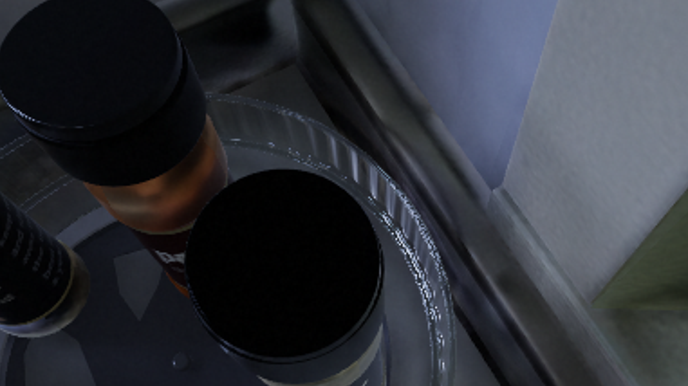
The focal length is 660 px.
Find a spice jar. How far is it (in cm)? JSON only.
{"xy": [286, 229], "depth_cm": 13.3}
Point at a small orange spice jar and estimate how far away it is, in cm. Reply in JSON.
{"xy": [114, 53], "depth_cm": 14.5}
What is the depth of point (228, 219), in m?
0.134
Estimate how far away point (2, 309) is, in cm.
21.7
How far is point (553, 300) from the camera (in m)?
0.213
